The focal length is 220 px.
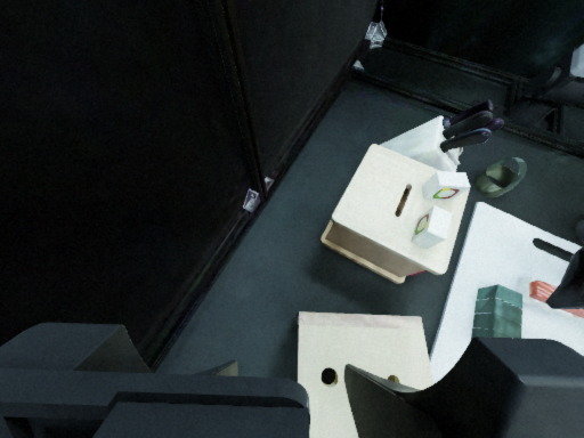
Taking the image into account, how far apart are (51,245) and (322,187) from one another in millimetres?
375

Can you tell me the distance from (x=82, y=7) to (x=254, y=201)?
0.929 ft

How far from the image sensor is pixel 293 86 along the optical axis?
35.8 cm

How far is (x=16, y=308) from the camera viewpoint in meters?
0.144

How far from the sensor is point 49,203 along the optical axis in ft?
0.443

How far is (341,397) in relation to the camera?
20.0 cm

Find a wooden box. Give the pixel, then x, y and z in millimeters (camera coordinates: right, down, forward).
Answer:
(384, 200), at (127, -26, 301)

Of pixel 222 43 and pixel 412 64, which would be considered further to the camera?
pixel 412 64

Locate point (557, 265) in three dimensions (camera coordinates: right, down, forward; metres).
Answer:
(0.445, 0.078, 0.371)

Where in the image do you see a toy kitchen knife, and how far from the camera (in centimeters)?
(478, 122), 29.4 centimeters

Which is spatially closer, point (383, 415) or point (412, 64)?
point (383, 415)

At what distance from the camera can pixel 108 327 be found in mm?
47

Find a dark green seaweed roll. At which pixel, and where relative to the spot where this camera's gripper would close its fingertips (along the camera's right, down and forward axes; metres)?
(494, 291), offset (0.294, 0.011, 0.181)

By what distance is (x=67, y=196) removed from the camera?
0.142 m

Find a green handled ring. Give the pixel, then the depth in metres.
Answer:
(480,179), 0.429 metres

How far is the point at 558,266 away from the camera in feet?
1.214

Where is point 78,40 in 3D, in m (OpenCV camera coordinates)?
(-0.111, -0.093, 0.115)

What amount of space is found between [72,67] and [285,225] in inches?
12.63

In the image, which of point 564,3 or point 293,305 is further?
point 564,3

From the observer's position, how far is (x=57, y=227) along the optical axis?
14.5 cm

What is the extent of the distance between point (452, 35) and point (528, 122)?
12.21 inches
